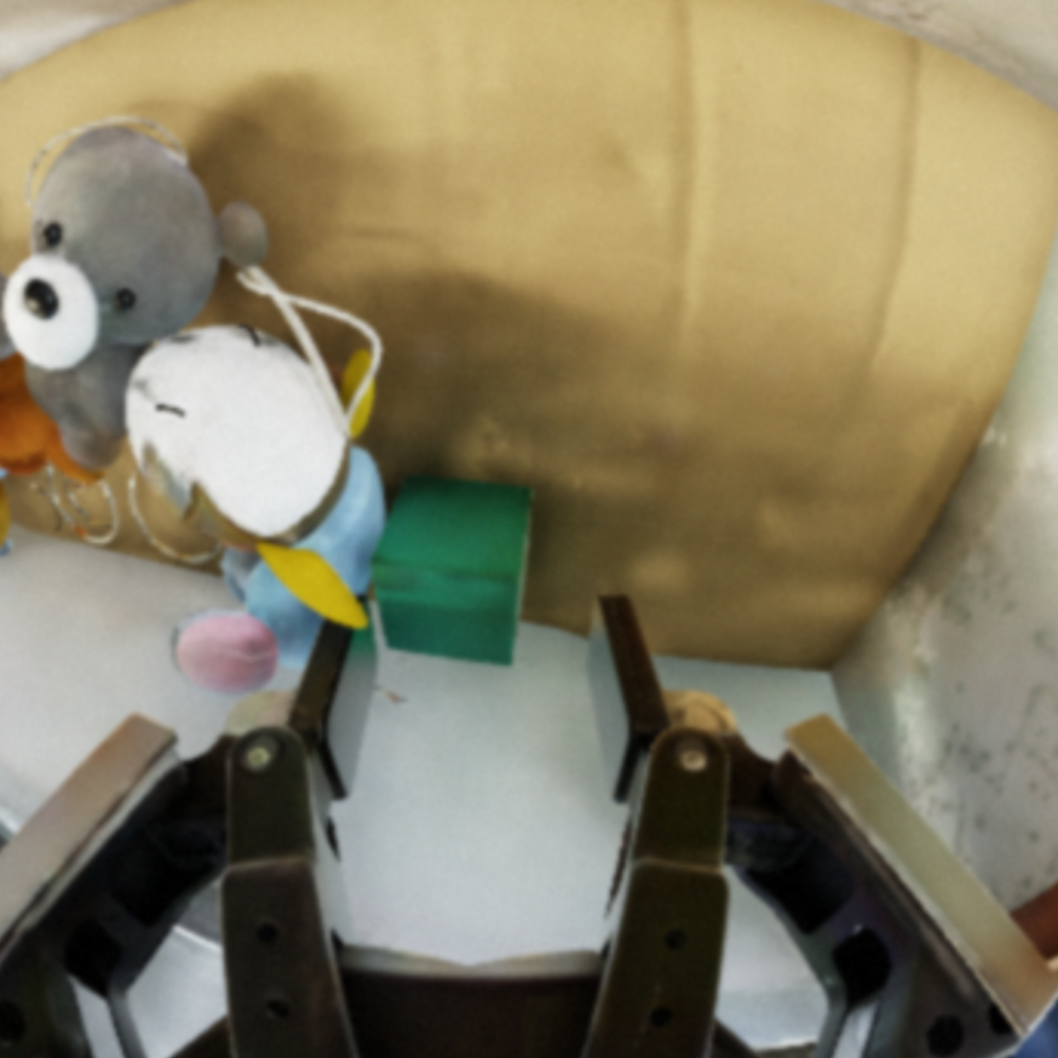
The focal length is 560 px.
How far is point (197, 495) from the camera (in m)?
0.074
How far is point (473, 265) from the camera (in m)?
0.091
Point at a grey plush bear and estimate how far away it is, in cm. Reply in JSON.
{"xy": [75, 326], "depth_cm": 6.7}
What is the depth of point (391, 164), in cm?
8.3
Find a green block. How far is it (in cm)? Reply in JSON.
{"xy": [430, 599], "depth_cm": 11.1}
